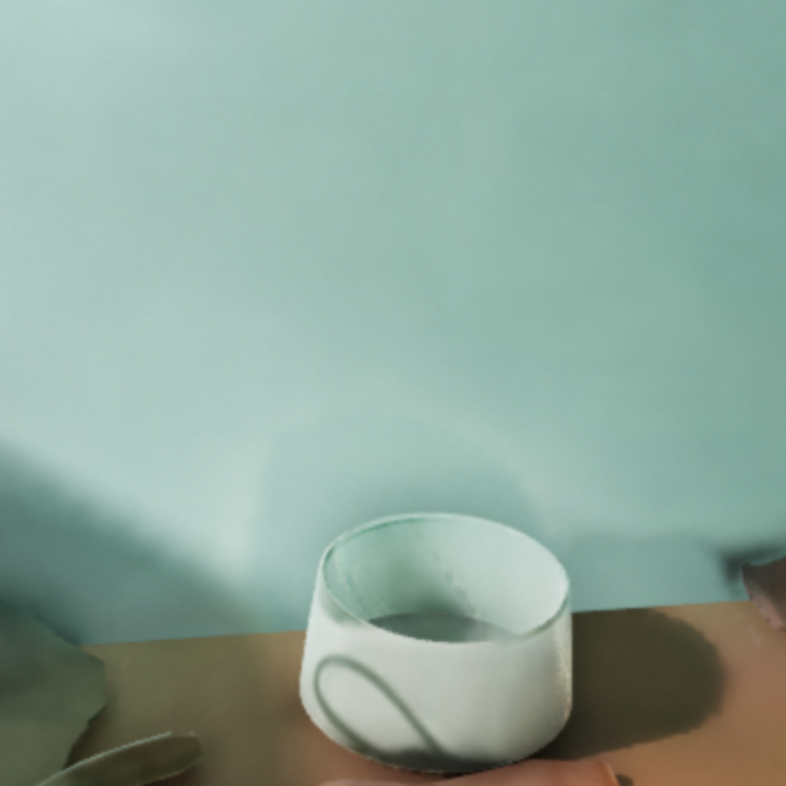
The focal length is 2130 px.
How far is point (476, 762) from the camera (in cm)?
46.7
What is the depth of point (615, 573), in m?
0.543
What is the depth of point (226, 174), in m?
0.455
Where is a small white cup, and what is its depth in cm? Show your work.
Location: (465, 624)
Edges: (306, 642), (571, 642)
Apparent size = 571 - 306 = 265 px
Actual size ~ 5.9 cm
Distance = focal length * actual size / apparent size = 2130 * 5.9 / 265 = 47.4 cm
